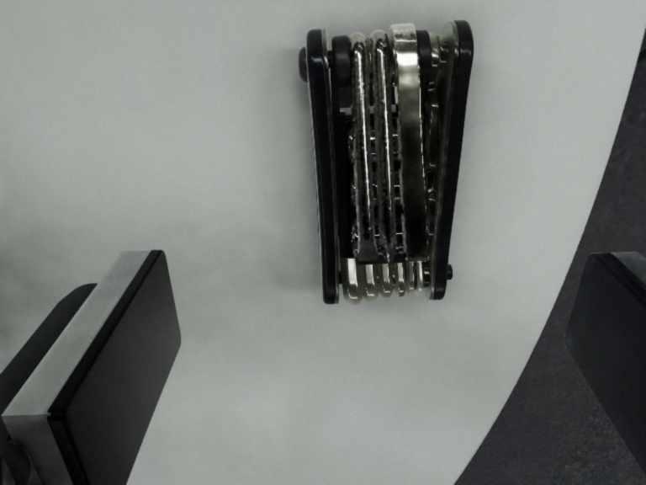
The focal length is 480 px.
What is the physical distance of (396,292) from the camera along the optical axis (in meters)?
0.163

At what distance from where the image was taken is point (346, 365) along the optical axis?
207 millimetres

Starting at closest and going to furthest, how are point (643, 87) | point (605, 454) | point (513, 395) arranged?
point (643, 87) < point (513, 395) < point (605, 454)

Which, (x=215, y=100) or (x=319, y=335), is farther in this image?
(x=319, y=335)

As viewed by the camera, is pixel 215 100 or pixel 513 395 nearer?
pixel 215 100

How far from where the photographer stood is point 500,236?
17.7cm

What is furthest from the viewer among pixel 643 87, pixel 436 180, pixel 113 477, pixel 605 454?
pixel 605 454

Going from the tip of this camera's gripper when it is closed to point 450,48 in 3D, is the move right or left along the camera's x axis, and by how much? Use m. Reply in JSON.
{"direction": "right", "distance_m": 0.025}

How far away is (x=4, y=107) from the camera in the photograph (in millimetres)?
156

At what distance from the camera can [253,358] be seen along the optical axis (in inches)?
8.09

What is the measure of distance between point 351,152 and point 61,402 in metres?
0.101

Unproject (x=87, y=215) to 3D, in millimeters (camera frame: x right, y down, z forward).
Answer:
(-85, -10, 174)

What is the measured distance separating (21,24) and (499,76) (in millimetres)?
147

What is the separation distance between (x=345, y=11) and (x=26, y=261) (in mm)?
147

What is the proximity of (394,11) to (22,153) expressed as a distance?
0.131m

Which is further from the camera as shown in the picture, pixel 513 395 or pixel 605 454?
pixel 605 454

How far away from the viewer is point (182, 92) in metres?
0.154

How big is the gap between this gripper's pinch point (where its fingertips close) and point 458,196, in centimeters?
8.8

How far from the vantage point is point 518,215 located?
17.3 cm

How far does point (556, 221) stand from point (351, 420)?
0.125 m

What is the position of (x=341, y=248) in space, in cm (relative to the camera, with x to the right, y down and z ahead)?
(0.7, 0.2, 16.6)

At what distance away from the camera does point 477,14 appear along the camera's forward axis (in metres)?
0.143

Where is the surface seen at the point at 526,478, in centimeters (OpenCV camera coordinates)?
(57.9, 67.0, 136.7)

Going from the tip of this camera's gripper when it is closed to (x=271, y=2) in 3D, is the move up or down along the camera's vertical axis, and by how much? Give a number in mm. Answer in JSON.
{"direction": "up", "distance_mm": 77}

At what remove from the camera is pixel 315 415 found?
0.727 feet

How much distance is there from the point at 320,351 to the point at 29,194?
12.5cm

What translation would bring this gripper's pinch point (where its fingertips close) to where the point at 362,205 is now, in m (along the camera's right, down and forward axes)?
(0.002, -0.016, 0.037)
